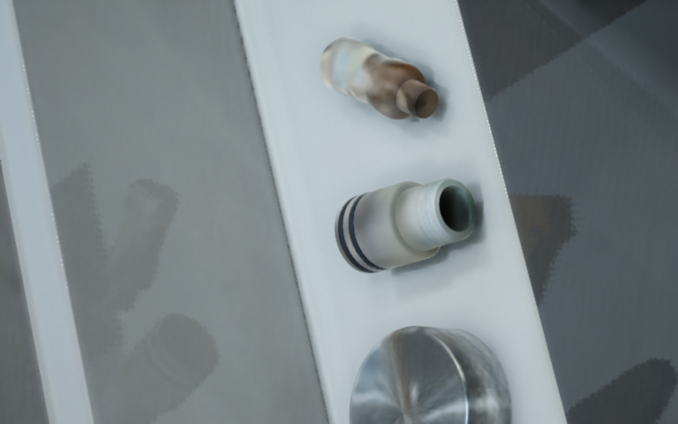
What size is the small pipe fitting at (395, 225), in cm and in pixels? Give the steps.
True span ~ 4.8 cm
Edges: (336, 242), (474, 203)
Apparent span = sqrt((474 - 336)**2 + (242 - 203)**2) = 143 px
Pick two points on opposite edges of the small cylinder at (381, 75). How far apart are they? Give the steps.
True span ~ 1.7 cm
Edges: (367, 104), (390, 58)
Apparent span = sqrt((390 - 367)**2 + (104 - 58)**2) = 51 px
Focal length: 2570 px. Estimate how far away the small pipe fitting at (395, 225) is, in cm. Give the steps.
Distance = focal length * true span / apparent span = 2570 * 4.8 / 143 = 86.3 cm
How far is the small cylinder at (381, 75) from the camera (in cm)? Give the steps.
Distance = focal length * true span / apparent span = 2570 * 1.7 / 51 = 85.7 cm
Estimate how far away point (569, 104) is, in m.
0.862
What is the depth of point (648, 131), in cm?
88.7
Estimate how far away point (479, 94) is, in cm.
83.2
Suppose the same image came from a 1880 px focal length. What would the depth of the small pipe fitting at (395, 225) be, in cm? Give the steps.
Distance = focal length * true span / apparent span = 1880 * 4.8 / 143 = 63.1 cm
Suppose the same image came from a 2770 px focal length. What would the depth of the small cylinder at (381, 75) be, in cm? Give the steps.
Distance = focal length * true span / apparent span = 2770 * 1.7 / 51 = 92.3 cm
